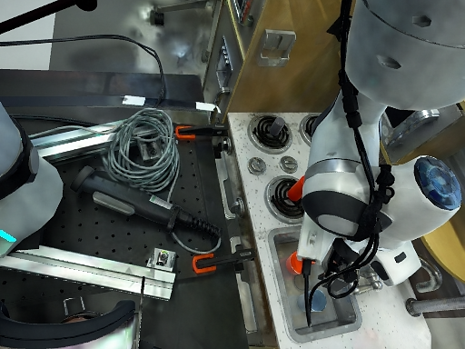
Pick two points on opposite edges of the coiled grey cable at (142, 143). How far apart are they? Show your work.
Actual span: about 11.5 cm
Edge pixels: (118, 131), (177, 162)
Apparent span = sqrt((177 - 118)^2 + (162 - 131)^2) = 67 px
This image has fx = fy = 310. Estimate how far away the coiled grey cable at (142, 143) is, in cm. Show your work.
Depth = focal length * actual span / apparent span = 310 * 11.5 / 67 = 53.2 cm
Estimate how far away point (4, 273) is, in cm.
46.4
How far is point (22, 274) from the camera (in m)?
0.47
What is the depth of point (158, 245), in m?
0.53
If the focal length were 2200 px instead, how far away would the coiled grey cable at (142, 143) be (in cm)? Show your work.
Depth = focal length * actual span / apparent span = 2200 * 11.5 / 67 = 377.6 cm
